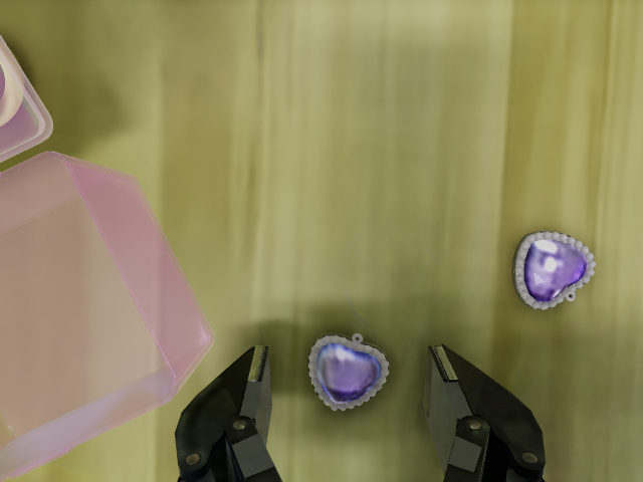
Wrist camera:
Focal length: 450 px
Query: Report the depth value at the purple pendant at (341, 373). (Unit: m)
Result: 0.180
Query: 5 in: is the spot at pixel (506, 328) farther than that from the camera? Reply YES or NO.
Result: YES
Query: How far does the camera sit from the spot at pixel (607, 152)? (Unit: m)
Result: 0.184
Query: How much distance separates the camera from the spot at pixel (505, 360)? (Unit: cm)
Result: 18.8
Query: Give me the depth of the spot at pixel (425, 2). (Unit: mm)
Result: 181
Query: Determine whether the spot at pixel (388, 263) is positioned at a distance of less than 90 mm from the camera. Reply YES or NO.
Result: NO
